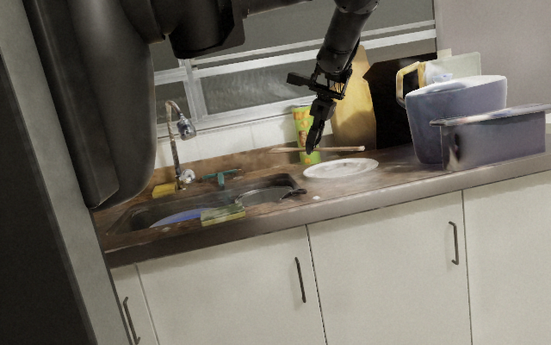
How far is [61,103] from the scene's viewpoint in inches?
14.70

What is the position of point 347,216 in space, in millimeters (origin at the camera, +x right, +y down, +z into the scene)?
(178, 107, 860)

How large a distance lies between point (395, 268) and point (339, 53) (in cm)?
56.3

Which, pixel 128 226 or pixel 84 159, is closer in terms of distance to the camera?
pixel 84 159

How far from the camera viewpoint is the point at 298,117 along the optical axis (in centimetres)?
124.1

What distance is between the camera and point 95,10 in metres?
0.44

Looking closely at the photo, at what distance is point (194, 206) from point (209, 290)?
1.376ft

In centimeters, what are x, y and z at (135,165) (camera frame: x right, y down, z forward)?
(-20.4, -1.1, 50.7)

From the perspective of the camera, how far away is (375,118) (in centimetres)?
130.1

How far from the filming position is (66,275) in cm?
33.9

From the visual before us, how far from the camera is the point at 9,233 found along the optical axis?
1.063 ft

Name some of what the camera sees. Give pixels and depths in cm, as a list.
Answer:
- yellow sponge (172, 186): 121.7 cm
- teal squeegee (220, 178): 122.5 cm
- wooden utensil (315, 148): 107.6 cm
- white plate (355, 166): 109.5 cm
- grey rectangular box (495, 139): 85.8 cm

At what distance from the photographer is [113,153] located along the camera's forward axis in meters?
0.48

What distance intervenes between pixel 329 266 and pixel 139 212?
670mm

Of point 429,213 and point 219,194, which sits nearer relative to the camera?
point 429,213

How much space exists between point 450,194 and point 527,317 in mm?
468

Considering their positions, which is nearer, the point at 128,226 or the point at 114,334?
the point at 114,334

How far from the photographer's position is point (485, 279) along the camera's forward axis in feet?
3.13
